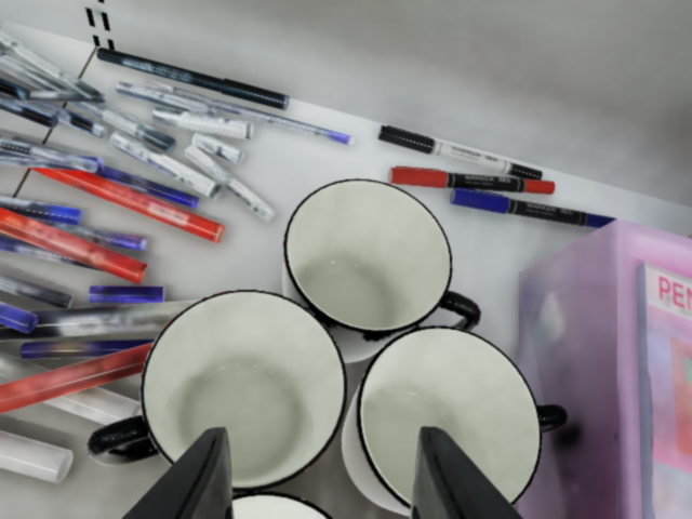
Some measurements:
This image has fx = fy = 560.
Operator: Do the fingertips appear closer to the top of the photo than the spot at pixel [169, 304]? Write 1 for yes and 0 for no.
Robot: 0
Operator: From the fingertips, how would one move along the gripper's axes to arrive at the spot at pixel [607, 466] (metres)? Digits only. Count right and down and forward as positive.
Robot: (+0.140, +0.147, +0.133)
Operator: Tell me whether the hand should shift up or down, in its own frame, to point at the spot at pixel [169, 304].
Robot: down
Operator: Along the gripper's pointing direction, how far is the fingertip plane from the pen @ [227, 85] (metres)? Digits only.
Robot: 0.380
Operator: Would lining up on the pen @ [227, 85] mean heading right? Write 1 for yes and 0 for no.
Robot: 0
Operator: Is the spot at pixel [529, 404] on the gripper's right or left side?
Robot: right
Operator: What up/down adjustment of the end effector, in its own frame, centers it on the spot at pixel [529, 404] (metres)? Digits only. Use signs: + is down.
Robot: +0.120
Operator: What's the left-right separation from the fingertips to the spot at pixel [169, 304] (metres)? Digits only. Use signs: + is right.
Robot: -0.096
